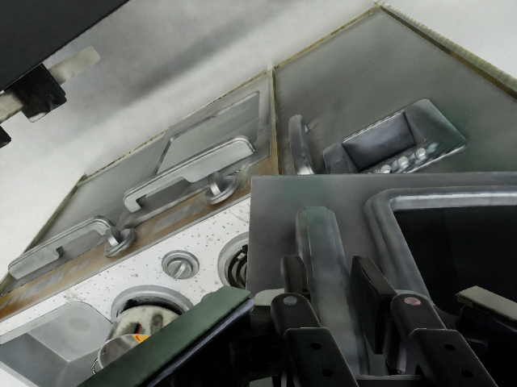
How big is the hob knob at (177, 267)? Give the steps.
Physical size ≈ 3.6 cm
Opposite edges: (168, 270), (192, 265)
Size in the image = √((192 - 168)² + (270 - 265)²) = 25 px
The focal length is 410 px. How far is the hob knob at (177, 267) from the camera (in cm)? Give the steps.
Depth = focal length × physical size / size in the image = 410 × 3.6 / 25 = 59.0 cm
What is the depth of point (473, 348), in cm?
11.5
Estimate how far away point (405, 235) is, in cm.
22.6
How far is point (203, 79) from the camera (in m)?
1.011
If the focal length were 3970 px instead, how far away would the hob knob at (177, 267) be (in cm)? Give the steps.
Depth = focal length × physical size / size in the image = 3970 × 3.6 / 25 = 571.7 cm
